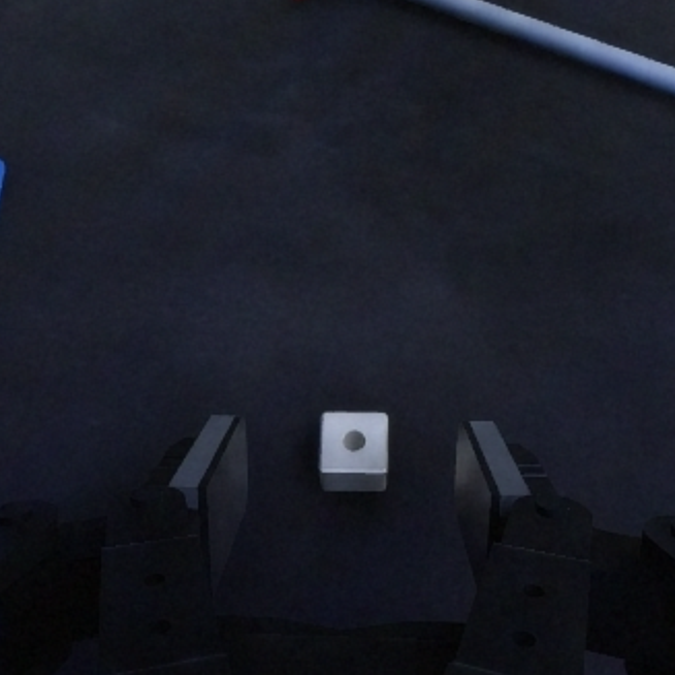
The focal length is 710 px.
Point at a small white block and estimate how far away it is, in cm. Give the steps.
Position in the image: (335, 463)
Opposite edges: (354, 412), (354, 490)
Apparent size = 490 - 412 = 78 px
True size ≈ 1.9 cm
Depth = focal length * true size / apparent size = 710 * 1.9 / 78 = 17.3 cm
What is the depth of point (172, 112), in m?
0.265
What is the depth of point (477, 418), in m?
0.191
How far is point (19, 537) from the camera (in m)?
0.102
